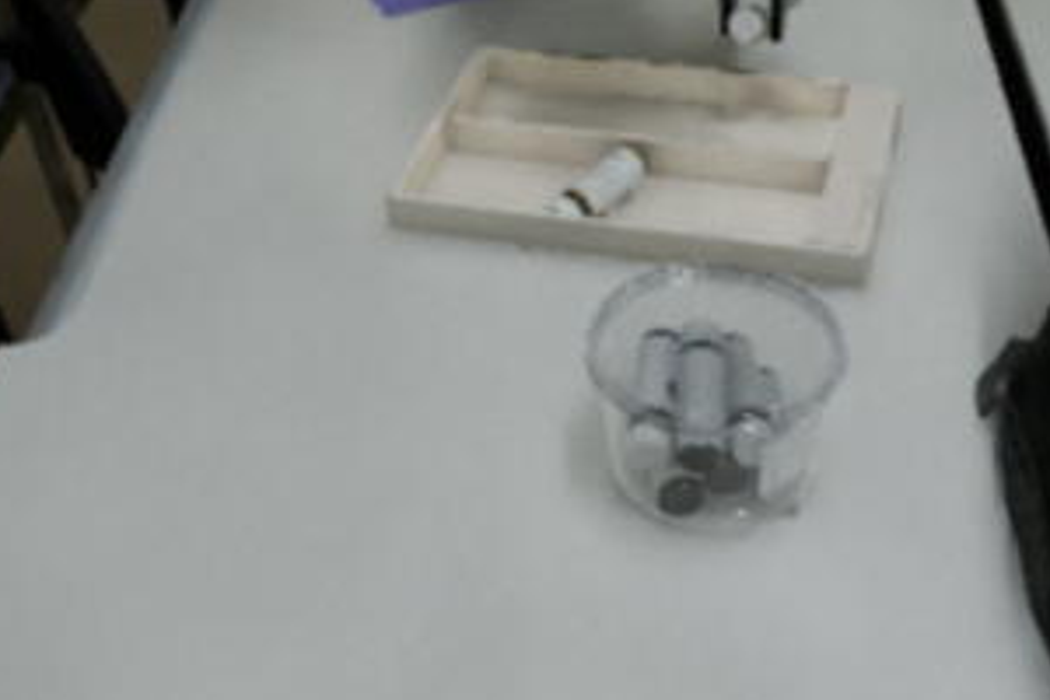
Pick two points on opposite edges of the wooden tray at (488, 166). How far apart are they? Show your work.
Physical size ≈ 29.2 cm
Opposite edges: (427, 131), (888, 188)
Size in the image = √((888 − 427)² + (188 − 131)²) = 465 px
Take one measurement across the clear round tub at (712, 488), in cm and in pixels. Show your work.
Physical size ≈ 9.9 cm
Opposite edges: (613, 460), (818, 467)
Size in the image = √((818 − 613)² + (467 − 460)²) = 205 px
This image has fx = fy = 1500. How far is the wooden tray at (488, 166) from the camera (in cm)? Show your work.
Depth = focal length × physical size / size in the image = 1500 × 29.2 / 465 = 94.2 cm
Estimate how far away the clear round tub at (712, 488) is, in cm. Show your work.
Depth = focal length × physical size / size in the image = 1500 × 9.9 / 205 = 72.4 cm
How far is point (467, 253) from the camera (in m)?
0.89
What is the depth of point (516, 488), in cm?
74.4
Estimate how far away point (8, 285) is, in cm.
203.7
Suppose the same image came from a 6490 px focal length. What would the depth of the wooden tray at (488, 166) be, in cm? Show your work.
Depth = focal length × physical size / size in the image = 6490 × 29.2 / 465 = 407.5 cm
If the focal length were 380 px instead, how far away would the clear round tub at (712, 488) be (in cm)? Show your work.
Depth = focal length × physical size / size in the image = 380 × 9.9 / 205 = 18.4 cm
